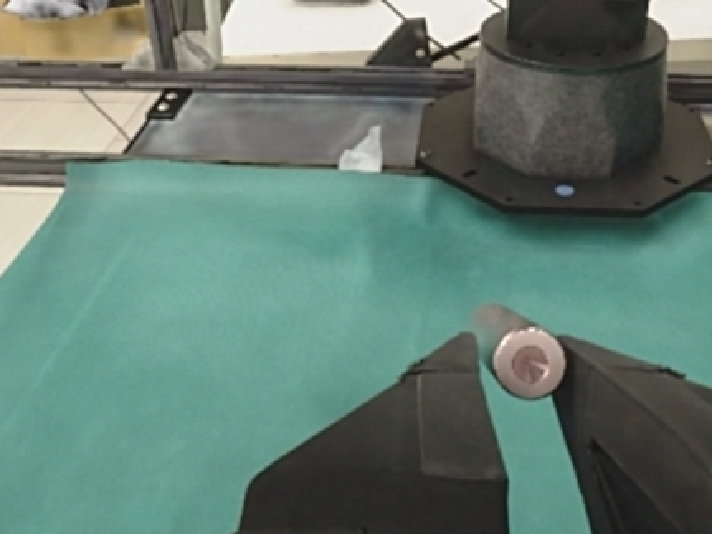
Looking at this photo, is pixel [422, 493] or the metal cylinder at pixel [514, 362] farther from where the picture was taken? the metal cylinder at pixel [514, 362]
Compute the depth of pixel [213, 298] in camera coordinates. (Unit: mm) 539 millimetres
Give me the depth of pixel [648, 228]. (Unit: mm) 577 millimetres
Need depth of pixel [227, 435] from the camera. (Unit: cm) 44.7 centimetres
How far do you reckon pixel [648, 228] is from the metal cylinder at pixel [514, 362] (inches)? 18.3 inches
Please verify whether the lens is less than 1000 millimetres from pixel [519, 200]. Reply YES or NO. YES
